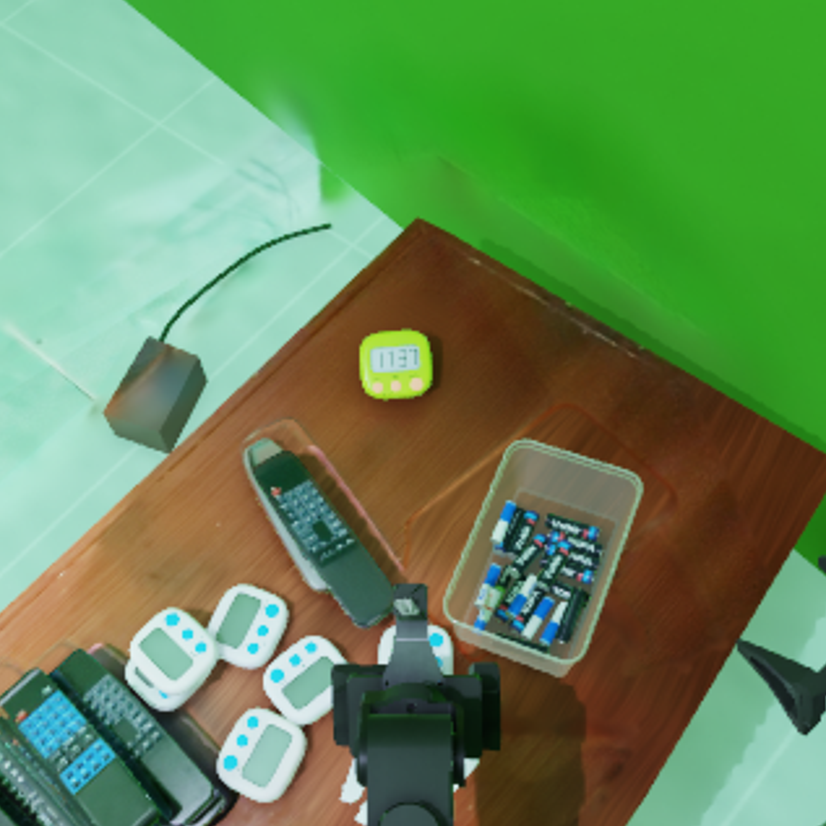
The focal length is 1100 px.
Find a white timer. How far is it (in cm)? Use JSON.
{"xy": [311, 676], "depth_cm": 99.3}
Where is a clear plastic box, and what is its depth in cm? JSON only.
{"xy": [519, 470], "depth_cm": 105.5}
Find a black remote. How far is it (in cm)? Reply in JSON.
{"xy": [300, 509], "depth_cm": 105.2}
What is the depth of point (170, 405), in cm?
148.3
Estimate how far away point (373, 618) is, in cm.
99.6
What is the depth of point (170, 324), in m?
1.620
